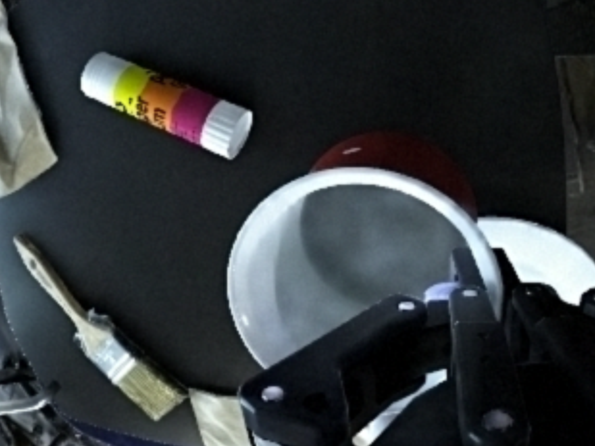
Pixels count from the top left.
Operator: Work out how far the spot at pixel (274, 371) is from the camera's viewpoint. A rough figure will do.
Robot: 4 in
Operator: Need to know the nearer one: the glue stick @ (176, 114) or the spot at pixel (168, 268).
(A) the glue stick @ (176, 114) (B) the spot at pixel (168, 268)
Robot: (A) the glue stick @ (176, 114)
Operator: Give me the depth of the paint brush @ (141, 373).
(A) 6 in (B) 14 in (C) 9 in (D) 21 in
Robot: (B) 14 in
